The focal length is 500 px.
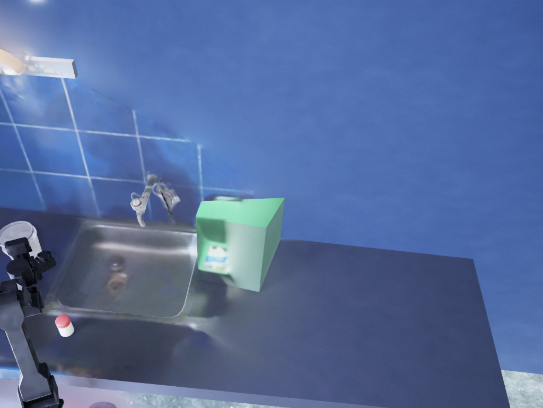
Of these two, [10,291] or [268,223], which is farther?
[268,223]

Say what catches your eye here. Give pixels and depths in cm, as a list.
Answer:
- green box (221, 235): 162.4 cm

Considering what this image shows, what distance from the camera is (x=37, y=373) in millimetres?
1254

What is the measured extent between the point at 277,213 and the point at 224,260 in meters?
0.237

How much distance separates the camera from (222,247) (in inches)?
64.42

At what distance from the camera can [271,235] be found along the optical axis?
5.529 feet

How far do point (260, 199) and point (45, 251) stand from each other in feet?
2.269

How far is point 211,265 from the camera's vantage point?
1.667 m

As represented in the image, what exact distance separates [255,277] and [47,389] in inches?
26.99

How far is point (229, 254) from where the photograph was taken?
1.642 meters

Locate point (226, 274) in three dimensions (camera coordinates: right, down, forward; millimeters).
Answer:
(-153, 237, 1671)

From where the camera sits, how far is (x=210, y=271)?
5.509 ft

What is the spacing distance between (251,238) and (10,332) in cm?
73.1

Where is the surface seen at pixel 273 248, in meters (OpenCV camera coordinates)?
(0.007, 0.159, 1.756)

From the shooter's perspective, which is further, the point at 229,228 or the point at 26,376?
the point at 229,228

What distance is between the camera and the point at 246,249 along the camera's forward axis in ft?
5.344

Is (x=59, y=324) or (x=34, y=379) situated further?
(x=59, y=324)

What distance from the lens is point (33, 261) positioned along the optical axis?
148.6 cm
